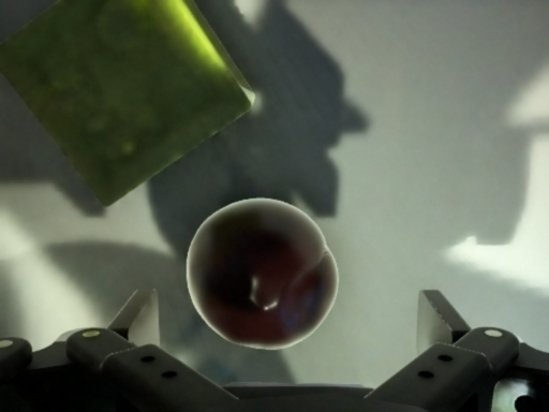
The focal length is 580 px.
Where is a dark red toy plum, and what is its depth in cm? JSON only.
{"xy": [256, 281], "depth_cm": 18.0}
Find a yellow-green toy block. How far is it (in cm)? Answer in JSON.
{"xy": [110, 92], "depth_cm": 16.6}
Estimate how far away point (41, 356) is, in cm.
13.9
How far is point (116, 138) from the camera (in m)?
0.169
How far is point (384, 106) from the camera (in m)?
0.220
